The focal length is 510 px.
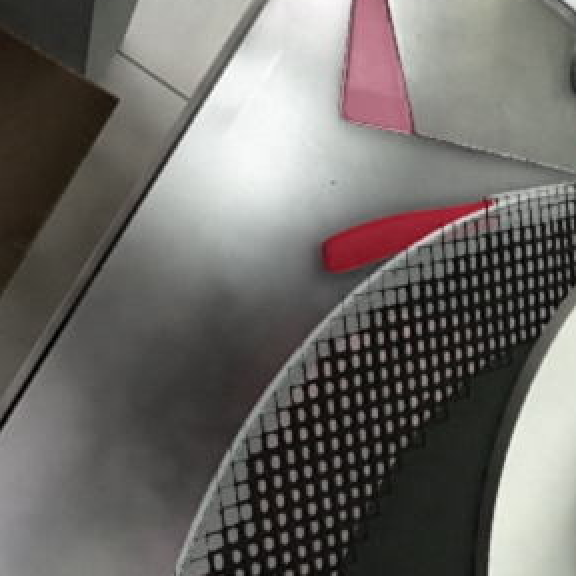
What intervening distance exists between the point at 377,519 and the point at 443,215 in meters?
0.151

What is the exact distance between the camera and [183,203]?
0.211 meters

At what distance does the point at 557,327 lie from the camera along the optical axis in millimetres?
162

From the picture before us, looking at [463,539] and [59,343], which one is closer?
[463,539]

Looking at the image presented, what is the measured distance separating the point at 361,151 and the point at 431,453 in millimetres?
140

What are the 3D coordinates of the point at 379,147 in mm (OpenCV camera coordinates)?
(45, -71, 242)

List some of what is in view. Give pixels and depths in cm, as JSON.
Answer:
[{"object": "grey metal sheet", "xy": [521, 75], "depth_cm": 26.2}]

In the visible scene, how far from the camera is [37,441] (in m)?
0.207

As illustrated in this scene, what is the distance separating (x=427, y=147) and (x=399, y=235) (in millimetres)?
51

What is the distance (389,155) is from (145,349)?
144mm

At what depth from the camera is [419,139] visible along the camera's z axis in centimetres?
25.0

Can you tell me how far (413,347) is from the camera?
0.483 feet

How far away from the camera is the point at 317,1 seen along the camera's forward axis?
0.707ft

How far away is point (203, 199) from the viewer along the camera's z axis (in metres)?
0.213

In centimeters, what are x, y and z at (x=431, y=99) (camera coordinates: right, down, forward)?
(7.2, -9.6, 24.3)

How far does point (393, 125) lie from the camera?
24.0cm

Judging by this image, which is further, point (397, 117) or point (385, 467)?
point (397, 117)

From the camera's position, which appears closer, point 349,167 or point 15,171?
point 349,167
